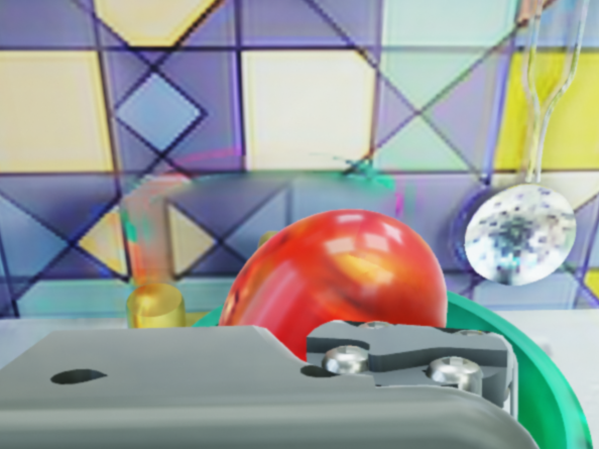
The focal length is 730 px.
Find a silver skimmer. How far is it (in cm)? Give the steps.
Location: (521, 214)
Endpoints: (469, 261), (571, 209)
Size in the image = √((571 − 469)² + (261 − 209)²) = 114 px
True size ≈ 4.6 cm
Distance = focal length × true size ÷ size in the image = 730 × 4.6 ÷ 114 = 29.5 cm
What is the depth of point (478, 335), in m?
0.071
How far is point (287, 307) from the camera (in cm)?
12.7
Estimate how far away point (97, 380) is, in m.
0.060
